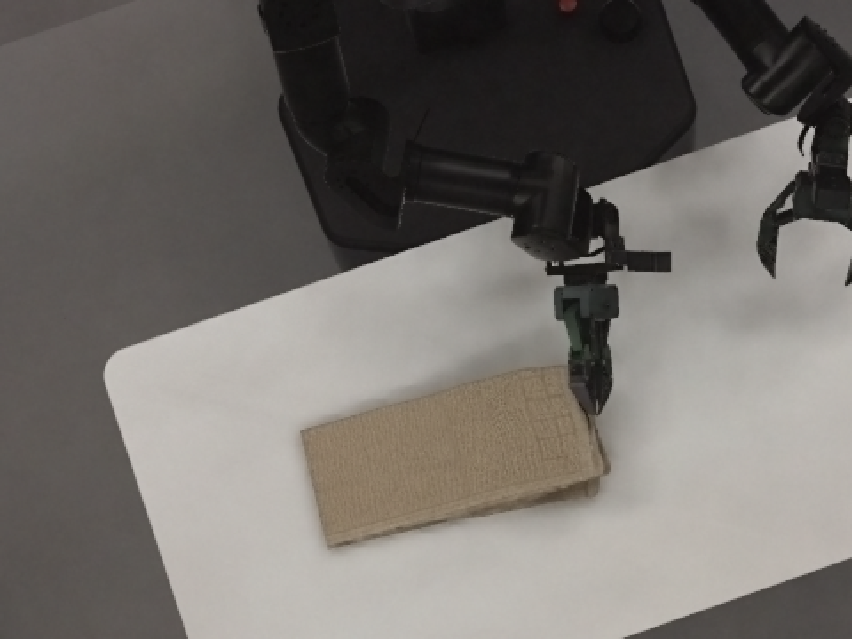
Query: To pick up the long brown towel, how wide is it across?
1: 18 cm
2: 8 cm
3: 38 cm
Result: 1
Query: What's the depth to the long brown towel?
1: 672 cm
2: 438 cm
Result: 2
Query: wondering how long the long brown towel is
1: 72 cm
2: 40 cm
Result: 2
